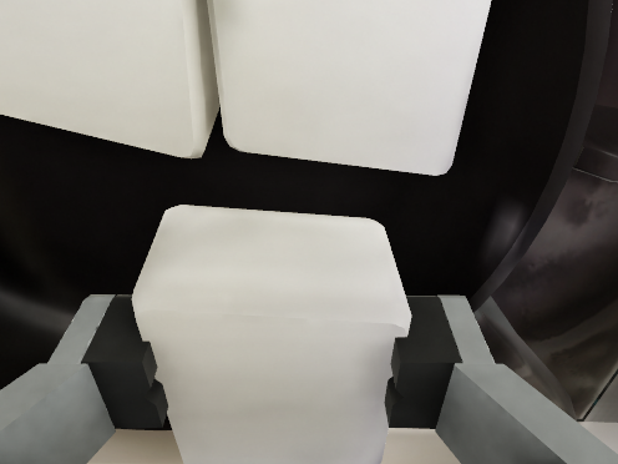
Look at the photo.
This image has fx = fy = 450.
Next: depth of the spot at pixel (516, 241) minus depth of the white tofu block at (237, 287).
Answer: Close to 36 mm.
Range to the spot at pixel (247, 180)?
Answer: Estimated at 126 mm.
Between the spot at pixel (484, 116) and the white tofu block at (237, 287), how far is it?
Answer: That's roughly 75 mm.
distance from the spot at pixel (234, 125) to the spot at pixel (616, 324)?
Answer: Somewhere around 191 mm.
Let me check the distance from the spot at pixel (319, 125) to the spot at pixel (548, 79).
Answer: Around 48 mm.
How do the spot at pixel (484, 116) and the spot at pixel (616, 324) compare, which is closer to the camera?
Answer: The spot at pixel (484, 116) sits closer.
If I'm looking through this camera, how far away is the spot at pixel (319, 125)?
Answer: The spot at pixel (319, 125) sits about 86 mm away.
